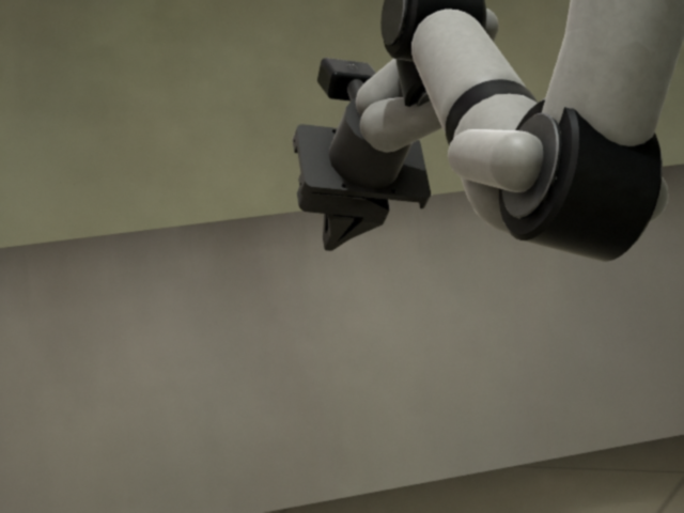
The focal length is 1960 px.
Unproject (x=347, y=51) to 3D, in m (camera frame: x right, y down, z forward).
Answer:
(0.007, -0.241, 2.316)

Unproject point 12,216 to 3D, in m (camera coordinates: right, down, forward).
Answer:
(-0.365, -0.044, 2.177)

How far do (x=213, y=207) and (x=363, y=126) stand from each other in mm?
826

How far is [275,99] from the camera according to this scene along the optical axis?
228.6 cm

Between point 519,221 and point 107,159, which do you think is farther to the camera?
point 107,159

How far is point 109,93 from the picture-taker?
2.205m

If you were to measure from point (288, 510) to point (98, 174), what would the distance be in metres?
0.490

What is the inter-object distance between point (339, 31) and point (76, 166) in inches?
13.93

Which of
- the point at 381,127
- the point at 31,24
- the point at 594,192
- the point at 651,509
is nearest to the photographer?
the point at 594,192

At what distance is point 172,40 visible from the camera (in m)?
2.228

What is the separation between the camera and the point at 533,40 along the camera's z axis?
241.4 centimetres

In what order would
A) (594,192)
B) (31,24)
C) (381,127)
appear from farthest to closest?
1. (31,24)
2. (381,127)
3. (594,192)

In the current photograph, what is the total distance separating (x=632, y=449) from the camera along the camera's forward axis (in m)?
2.573

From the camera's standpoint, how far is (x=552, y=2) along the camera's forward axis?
241.8 cm

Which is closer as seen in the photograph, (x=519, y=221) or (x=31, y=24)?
(x=519, y=221)

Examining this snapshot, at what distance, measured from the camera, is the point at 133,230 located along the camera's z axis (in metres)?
2.235

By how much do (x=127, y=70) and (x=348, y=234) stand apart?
73.2cm

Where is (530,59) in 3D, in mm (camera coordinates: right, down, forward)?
(232, -242, 2415)

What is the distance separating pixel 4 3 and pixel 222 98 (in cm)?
27.5

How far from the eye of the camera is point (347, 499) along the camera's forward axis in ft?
7.967

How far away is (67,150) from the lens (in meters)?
2.194

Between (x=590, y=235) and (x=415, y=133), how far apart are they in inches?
12.98

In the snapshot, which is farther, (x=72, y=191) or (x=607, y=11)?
(x=72, y=191)
